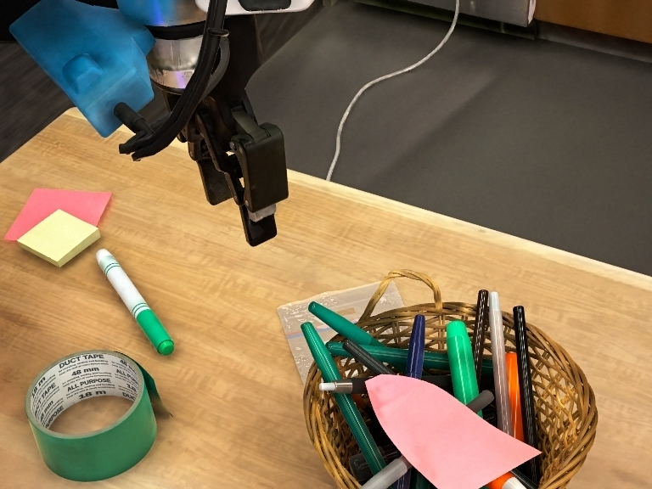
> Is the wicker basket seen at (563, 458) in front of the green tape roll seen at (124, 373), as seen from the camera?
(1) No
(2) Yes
2
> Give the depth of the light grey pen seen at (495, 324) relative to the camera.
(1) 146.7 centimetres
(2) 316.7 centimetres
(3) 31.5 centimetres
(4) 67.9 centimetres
4
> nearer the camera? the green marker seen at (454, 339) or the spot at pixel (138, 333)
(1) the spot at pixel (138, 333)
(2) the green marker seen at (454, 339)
2
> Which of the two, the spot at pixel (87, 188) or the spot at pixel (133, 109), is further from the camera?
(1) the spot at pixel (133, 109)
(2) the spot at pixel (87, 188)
2
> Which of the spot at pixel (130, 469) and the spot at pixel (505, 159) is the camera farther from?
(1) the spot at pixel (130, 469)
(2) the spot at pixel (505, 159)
2
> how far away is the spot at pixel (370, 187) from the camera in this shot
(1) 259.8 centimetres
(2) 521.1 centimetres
1
